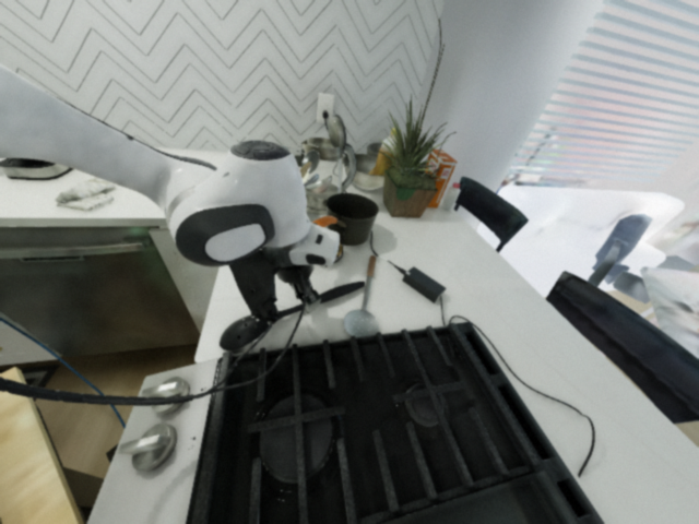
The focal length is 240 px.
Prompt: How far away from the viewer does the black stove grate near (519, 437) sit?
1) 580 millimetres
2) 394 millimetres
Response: 2)

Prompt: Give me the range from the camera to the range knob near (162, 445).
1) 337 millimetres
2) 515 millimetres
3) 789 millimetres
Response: 1)

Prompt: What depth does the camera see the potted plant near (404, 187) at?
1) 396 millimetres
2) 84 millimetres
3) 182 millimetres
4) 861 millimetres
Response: 4)

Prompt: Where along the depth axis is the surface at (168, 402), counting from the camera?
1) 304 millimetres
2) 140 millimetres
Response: 1)

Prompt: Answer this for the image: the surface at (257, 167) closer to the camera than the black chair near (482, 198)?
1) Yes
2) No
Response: 1)

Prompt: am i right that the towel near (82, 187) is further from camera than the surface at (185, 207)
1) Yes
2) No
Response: 1)

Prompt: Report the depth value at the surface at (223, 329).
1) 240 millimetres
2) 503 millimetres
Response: 2)

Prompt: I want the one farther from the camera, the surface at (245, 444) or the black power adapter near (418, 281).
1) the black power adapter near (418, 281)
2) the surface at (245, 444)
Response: 1)

